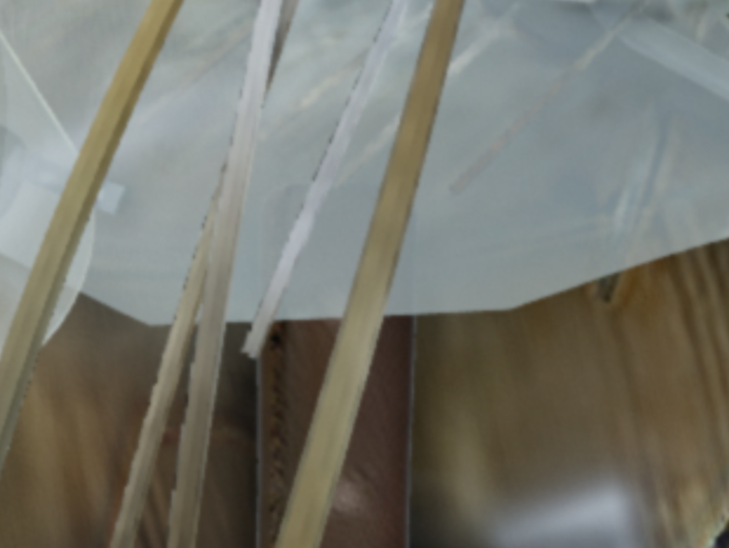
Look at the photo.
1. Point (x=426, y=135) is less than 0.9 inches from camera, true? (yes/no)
no
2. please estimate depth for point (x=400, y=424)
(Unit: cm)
approx. 14.5 centimetres
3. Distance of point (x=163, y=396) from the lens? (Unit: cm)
approx. 7.6 centimetres
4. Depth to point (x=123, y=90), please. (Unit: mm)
approx. 48 millimetres
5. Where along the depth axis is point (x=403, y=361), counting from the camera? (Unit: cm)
approx. 14.7 centimetres
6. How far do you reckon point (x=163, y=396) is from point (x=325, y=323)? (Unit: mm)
approx. 72 millimetres
